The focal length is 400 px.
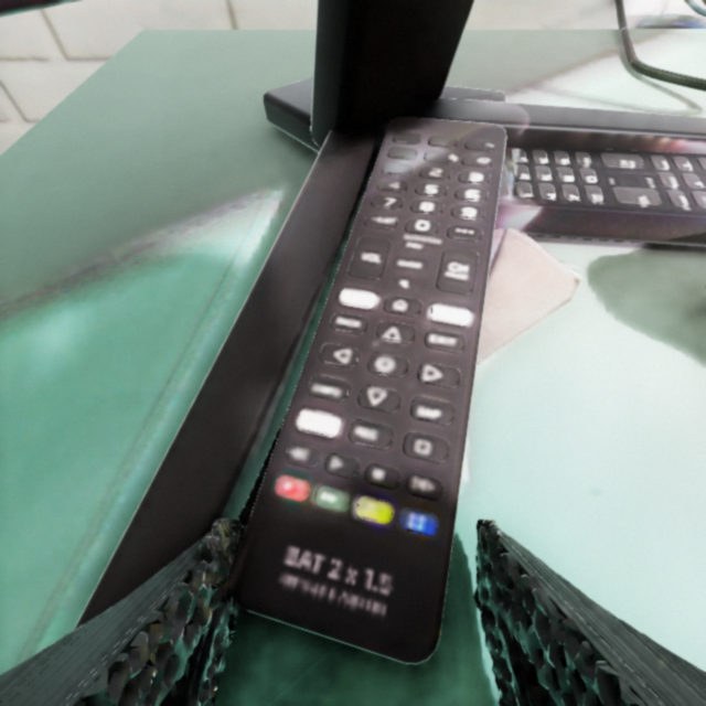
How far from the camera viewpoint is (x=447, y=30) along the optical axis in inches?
6.08

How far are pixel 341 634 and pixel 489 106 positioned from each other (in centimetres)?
20.7

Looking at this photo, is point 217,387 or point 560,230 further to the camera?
point 560,230

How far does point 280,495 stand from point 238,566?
16 millimetres

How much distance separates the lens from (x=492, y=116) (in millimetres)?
177

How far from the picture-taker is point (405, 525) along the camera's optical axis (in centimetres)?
8.7

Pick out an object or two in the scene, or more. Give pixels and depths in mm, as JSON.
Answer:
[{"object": "black remote", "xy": [410, 256], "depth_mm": 124}]

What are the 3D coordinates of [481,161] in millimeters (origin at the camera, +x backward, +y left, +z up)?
(-142, -45, 68)

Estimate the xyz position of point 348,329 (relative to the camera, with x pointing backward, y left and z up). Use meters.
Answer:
(-0.112, 0.001, 0.007)

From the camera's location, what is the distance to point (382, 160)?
0.483 ft

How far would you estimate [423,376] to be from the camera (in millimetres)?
104

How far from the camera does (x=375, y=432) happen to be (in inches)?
3.84

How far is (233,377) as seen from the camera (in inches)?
4.30

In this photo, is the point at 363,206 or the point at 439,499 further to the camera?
the point at 363,206

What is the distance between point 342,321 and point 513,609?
0.076 meters

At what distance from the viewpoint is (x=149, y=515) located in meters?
0.092

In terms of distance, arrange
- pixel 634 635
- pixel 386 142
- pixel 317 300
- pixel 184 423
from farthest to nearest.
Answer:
pixel 386 142, pixel 317 300, pixel 184 423, pixel 634 635

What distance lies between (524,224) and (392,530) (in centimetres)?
13.6
